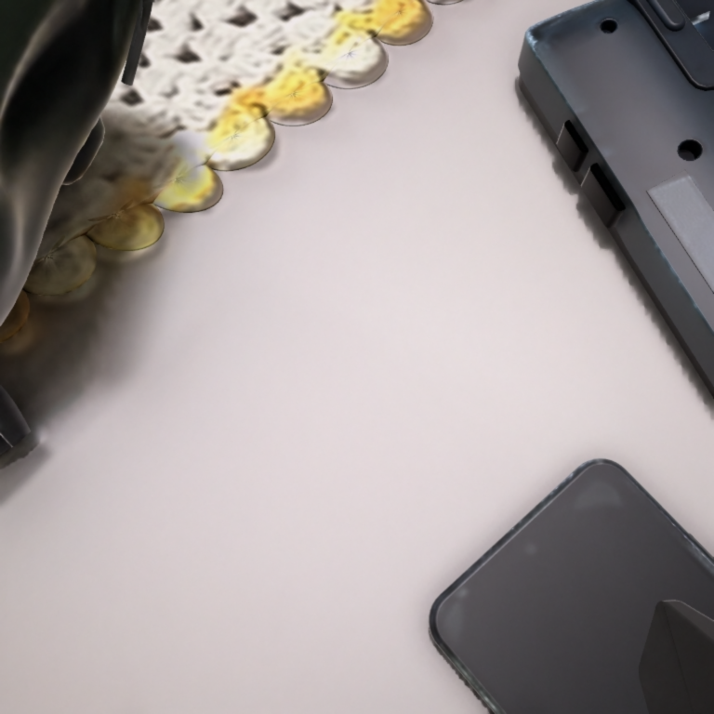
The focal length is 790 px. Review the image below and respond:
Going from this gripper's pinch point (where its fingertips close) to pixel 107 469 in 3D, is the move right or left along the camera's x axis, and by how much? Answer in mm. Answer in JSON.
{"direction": "left", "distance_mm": 70}

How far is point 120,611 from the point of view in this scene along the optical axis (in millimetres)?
236

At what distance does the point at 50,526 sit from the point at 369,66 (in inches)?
7.63

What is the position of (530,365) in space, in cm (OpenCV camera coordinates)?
(5.6, 0.3, 25.8)

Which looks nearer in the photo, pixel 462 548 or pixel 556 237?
pixel 462 548

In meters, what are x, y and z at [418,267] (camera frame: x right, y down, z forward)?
(0.021, -0.030, 0.269)

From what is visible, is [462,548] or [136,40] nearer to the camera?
[136,40]

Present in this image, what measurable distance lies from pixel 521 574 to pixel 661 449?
0.062 m

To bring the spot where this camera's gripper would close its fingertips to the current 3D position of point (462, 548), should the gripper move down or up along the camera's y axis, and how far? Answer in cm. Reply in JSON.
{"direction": "down", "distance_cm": 2.0}

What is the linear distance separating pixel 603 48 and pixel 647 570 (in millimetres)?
164

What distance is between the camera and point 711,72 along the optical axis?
0.250m

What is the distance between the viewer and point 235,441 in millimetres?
252

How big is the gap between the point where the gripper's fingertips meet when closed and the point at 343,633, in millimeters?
133

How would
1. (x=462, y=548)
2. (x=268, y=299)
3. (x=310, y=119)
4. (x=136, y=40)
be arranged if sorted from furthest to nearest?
(x=310, y=119) → (x=268, y=299) → (x=462, y=548) → (x=136, y=40)

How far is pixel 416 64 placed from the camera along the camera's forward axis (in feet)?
0.969

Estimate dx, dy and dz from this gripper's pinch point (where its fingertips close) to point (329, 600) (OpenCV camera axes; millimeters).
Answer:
(1, 35, 129)

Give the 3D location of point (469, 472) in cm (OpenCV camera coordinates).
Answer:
(3.5, 3.6, 24.7)

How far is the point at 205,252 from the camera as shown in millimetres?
273

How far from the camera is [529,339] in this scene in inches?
10.25

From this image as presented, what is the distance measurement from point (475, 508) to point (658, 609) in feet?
0.448

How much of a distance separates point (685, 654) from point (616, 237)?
191 mm

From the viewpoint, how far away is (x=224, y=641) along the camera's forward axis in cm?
23.3

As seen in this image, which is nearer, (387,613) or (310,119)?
(387,613)

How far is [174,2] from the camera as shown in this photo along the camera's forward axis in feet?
0.994

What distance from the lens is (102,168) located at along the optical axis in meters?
0.280

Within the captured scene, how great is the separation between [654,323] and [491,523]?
0.284ft

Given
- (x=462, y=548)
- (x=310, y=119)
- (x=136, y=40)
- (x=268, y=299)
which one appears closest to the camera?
(x=136, y=40)
